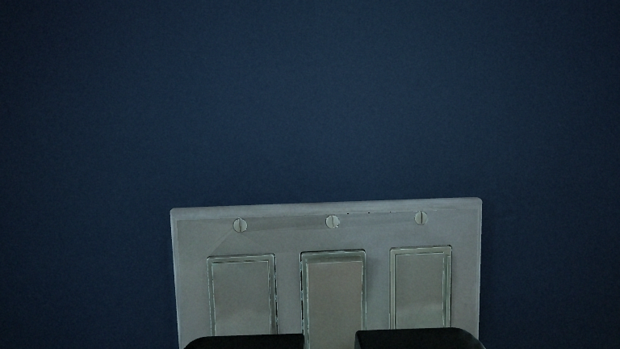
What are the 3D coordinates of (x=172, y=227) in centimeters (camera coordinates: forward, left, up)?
(14.3, 6.8, -2.6)

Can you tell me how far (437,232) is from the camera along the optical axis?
5.92 inches

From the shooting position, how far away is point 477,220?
5.96 inches

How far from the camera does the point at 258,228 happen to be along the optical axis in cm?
14.4

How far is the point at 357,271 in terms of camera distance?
14.4cm

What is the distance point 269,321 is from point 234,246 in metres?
0.042

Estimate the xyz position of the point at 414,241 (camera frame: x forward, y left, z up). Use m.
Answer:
(0.150, -0.054, -0.034)

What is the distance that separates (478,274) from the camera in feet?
0.506

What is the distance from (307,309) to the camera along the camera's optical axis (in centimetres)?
14.9

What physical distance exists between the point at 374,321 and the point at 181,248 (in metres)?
0.106

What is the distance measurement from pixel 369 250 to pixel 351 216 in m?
0.020

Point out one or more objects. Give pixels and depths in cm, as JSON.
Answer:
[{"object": "switch paddle", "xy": [232, 288], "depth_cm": 14.4}, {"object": "wall light switch", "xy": [448, 224], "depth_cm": 15.0}]

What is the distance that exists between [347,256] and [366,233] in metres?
0.015

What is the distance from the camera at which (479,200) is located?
153 millimetres

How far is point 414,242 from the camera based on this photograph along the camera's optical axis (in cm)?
15.0
